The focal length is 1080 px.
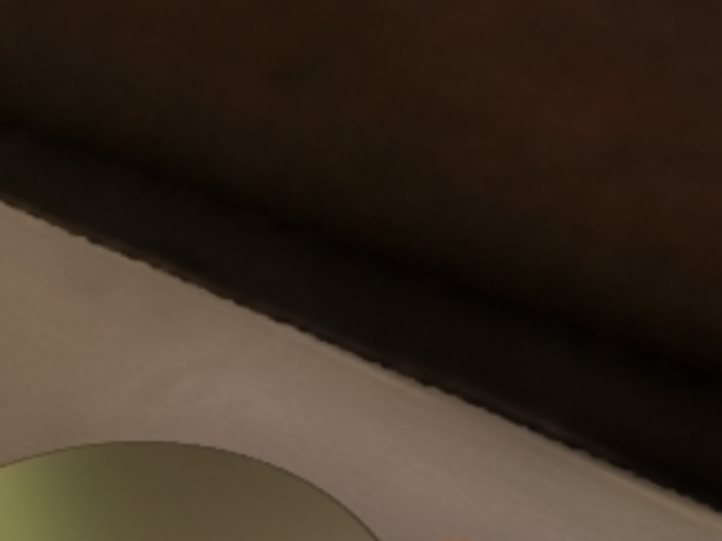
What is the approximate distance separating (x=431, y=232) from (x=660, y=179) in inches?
1.92

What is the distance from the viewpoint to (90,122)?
10.64 inches

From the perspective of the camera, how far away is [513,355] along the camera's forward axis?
7.79 inches

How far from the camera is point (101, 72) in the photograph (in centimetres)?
26.0

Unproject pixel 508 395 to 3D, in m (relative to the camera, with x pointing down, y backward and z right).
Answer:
(0.021, -0.188, 0.024)

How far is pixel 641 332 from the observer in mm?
198

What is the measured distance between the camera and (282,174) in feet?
0.775

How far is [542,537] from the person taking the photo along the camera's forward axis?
0.519 feet

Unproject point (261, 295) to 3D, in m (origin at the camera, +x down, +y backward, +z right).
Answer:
(0.005, -0.215, -0.020)

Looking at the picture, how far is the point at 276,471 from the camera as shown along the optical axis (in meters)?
0.143

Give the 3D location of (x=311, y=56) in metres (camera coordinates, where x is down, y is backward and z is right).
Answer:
(-0.043, -0.218, -0.010)

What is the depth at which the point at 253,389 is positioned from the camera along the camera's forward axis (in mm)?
188

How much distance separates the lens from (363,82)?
0.697 ft
